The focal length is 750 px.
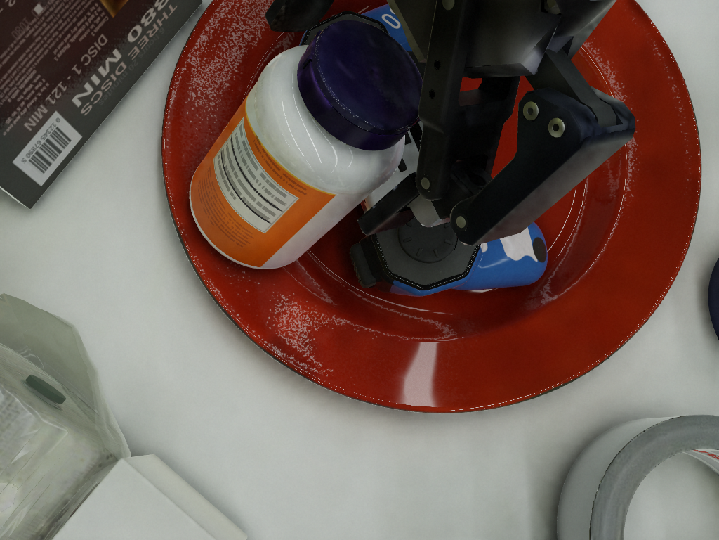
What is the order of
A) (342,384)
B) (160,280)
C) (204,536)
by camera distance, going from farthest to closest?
(160,280)
(342,384)
(204,536)

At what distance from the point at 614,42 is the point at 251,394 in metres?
0.25

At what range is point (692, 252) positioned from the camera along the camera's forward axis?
0.38m

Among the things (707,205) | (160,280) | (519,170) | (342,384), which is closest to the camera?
(519,170)

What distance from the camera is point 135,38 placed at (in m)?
0.37

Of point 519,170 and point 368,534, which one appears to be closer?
point 519,170

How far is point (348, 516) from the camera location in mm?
337

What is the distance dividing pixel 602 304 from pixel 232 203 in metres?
0.17

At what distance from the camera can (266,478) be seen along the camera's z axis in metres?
0.34

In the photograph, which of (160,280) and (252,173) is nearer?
(252,173)

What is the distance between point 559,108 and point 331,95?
84mm

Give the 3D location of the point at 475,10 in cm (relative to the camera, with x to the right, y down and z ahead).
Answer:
(3.4, -7.6, 21.8)

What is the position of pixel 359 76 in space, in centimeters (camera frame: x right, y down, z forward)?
(0.0, -6.8, 26.3)

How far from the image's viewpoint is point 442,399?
32.7 cm

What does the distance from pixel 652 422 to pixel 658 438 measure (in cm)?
1.3

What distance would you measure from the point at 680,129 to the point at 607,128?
0.19 m

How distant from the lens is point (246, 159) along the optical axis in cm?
28.7

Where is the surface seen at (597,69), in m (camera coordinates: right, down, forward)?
(0.121, -0.102, 0.381)

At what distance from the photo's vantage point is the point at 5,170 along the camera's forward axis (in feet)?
1.11

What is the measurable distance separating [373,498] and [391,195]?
150 millimetres

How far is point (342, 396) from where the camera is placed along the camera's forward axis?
349mm

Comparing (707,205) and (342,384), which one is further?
(707,205)

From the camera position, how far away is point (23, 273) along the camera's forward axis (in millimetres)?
354
